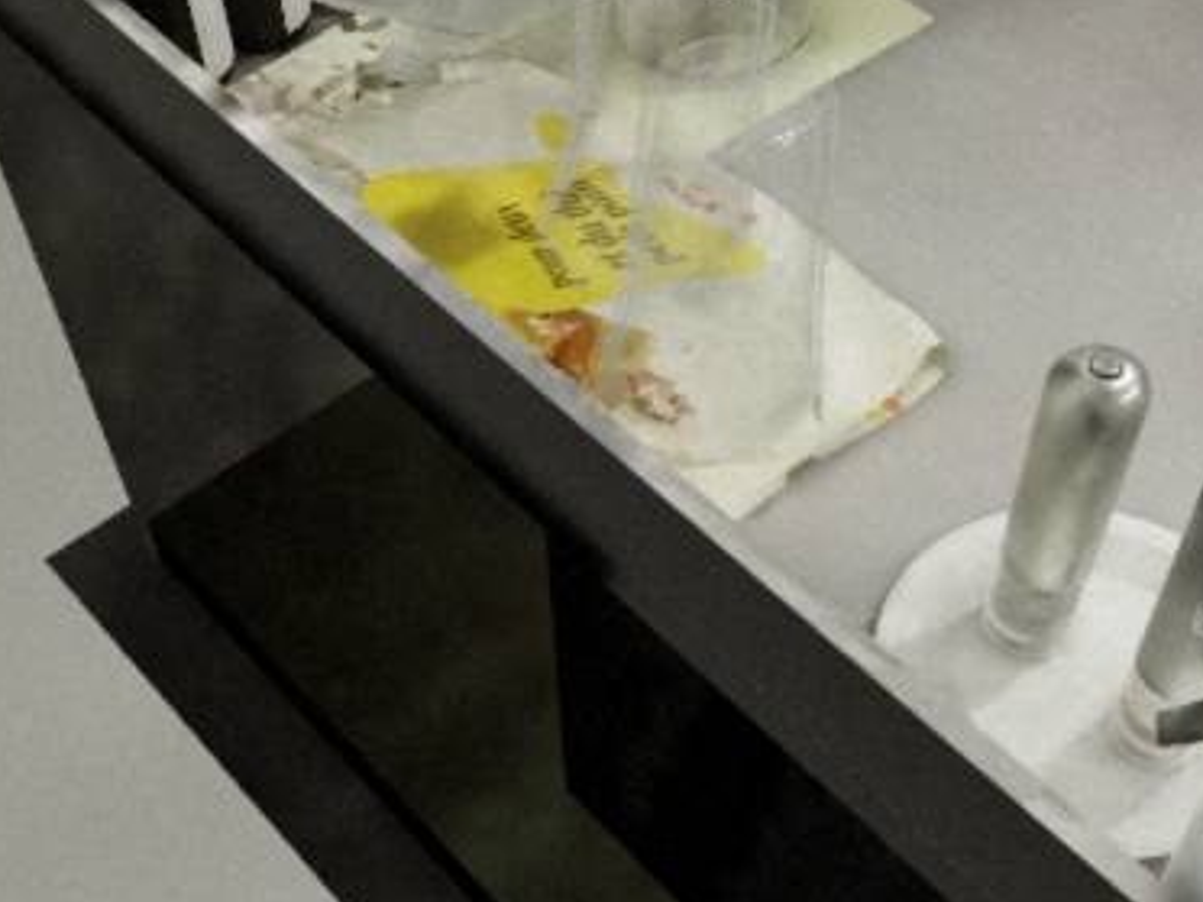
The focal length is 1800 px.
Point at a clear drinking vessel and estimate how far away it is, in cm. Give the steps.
Pixel: (745, 130)
Edges: (703, 461), (736, 35)
Size in pixels = sqrt((736 - 703)^2 + (461 - 35)^2) = 427 px
Real size ≈ 24.8 cm
Depth = focal length * real size / size in pixels = 1800 * 24.8 / 427 = 104.5 cm
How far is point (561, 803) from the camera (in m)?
1.924
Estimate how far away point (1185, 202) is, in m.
1.213
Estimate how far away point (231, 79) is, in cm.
134.3
